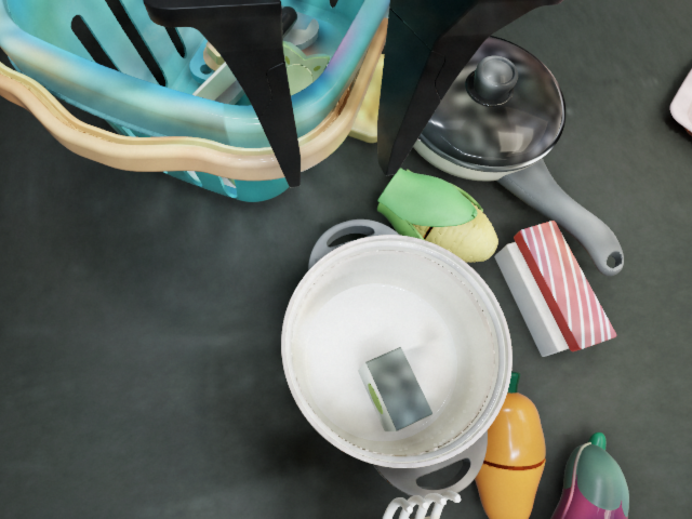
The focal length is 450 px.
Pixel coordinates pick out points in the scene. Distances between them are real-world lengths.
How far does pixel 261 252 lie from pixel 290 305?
0.082 meters

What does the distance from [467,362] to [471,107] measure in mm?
166

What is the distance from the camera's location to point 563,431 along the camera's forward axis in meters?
0.279

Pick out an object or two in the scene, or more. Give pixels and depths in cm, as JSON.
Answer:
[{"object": "white block", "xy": [507, 264], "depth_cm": 30.1}, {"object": "toy pan", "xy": [541, 191], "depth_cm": 30.6}, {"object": "white pot", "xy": [461, 331], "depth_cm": 28.4}, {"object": "red striped block", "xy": [546, 238], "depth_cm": 28.6}, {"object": "grey block", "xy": [393, 396], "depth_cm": 23.8}]

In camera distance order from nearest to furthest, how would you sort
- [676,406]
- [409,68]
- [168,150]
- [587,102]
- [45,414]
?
[409,68], [168,150], [45,414], [676,406], [587,102]

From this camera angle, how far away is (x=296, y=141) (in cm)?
14.6

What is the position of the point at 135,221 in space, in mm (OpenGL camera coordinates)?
(-143, 26, -302)

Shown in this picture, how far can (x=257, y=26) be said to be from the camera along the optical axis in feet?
0.341

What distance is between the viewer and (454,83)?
1.019 feet

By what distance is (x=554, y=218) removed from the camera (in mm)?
298

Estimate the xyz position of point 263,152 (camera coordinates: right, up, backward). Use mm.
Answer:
(-35, 45, -193)

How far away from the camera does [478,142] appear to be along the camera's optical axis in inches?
11.77

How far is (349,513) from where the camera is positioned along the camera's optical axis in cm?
25.2

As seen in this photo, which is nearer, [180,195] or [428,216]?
[428,216]

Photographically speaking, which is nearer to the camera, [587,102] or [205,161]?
[205,161]

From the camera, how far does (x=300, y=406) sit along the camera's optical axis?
21.4 cm

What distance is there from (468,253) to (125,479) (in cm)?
23.7

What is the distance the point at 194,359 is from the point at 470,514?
183 mm
